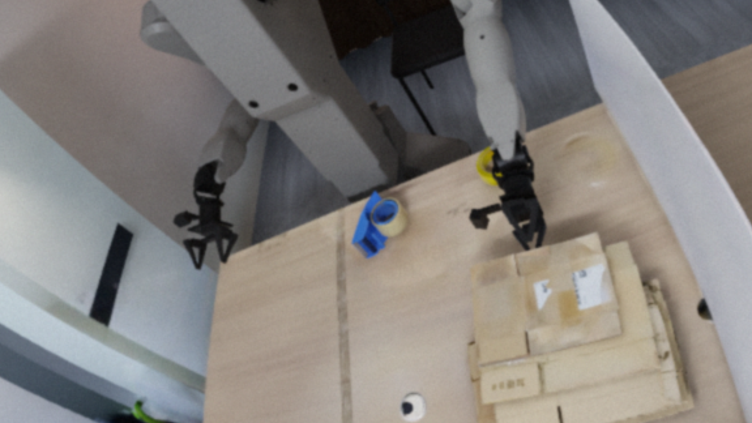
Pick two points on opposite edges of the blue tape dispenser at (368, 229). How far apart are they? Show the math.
Real span ≈ 15.5 cm
Opposite edges: (353, 245), (398, 201)
Span in the image = √((398 − 353)² + (245 − 201)²) = 63 px
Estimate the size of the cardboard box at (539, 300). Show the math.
Real span ≈ 25.7 cm
Opposite edges: (474, 317), (612, 283)
Span in the image = √((612 − 474)² + (317 − 283)²) = 142 px
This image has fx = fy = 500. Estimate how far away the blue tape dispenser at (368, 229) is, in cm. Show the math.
Distance = focal length × real span / span in the image = 500 × 15.5 / 63 = 123.0 cm
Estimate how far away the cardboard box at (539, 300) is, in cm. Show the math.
Distance = focal length × real span / span in the image = 500 × 25.7 / 142 = 90.5 cm
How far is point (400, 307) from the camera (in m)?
1.094
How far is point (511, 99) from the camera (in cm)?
99.9
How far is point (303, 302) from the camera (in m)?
1.225
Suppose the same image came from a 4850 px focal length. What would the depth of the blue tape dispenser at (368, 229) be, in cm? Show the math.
Distance = focal length × real span / span in the image = 4850 × 15.5 / 63 = 1193.3 cm
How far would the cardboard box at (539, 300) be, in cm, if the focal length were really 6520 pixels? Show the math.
Distance = focal length × real span / span in the image = 6520 × 25.7 / 142 = 1180.0 cm
